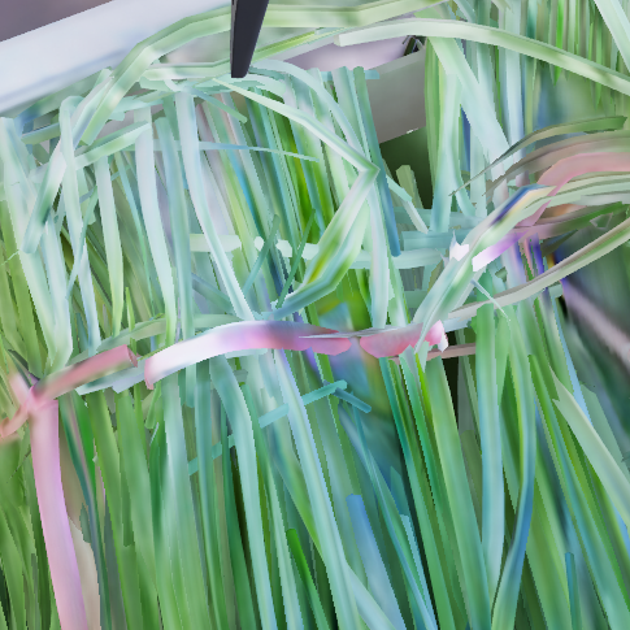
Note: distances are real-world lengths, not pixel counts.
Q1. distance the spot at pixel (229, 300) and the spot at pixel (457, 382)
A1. Around 11.4 centimeters

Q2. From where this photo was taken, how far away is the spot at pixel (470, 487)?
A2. Around 59.9 centimeters

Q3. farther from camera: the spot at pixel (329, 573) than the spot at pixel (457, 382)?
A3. No

